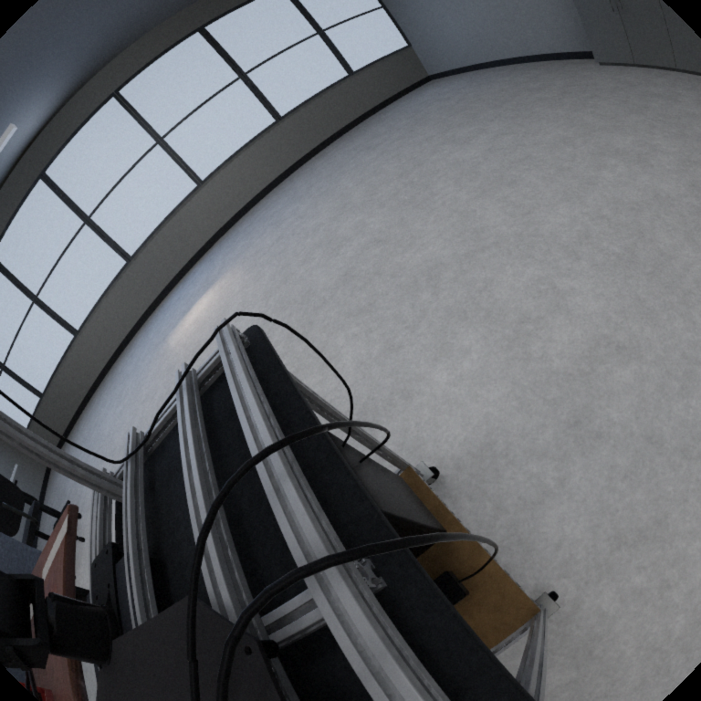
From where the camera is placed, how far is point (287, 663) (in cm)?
12.5

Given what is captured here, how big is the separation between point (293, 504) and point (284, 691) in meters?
0.108

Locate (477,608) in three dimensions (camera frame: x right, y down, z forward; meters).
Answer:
(0.216, 0.437, 0.395)

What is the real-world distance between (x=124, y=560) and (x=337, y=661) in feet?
0.708

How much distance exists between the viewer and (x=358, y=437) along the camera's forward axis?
1.696 ft

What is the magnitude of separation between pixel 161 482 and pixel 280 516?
241 millimetres

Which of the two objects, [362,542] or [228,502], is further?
[228,502]

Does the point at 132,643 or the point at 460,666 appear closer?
the point at 460,666

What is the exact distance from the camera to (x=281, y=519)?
0.149 metres

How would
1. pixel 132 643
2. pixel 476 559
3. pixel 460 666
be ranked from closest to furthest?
pixel 460 666 → pixel 132 643 → pixel 476 559

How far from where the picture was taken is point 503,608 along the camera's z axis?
373 millimetres

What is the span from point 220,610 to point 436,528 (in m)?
0.432

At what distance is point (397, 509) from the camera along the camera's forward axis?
39.1cm

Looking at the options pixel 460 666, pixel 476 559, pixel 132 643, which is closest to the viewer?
pixel 460 666

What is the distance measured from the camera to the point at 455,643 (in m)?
0.100

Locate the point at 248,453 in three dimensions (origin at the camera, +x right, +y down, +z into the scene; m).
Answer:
(-0.084, 0.085, 0.250)

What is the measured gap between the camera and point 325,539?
5.29 inches

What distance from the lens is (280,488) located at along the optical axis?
169mm

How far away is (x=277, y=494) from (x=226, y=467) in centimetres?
11.3

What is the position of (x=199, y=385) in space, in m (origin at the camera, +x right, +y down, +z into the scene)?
(-0.177, 0.041, 0.350)

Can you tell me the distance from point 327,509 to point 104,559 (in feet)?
0.868

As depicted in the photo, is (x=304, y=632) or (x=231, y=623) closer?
(x=231, y=623)

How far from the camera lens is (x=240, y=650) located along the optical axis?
9.6 cm
